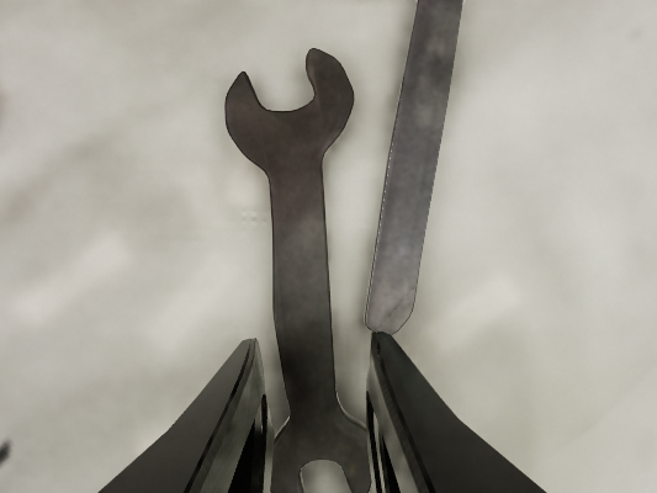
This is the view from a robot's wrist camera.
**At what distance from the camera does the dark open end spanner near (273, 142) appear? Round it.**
Its depth is about 12 cm.

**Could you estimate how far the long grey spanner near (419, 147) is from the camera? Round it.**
Roughly 12 cm.

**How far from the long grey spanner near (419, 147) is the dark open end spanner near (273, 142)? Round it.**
I get 4 cm.

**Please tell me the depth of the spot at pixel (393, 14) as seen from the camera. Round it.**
It's about 13 cm away.

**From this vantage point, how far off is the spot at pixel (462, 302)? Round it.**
It's 12 cm away.

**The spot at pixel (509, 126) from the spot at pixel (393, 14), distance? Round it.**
I get 4 cm.

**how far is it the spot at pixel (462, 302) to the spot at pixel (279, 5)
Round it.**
roughly 10 cm

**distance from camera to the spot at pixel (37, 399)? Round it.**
12 cm from the camera.

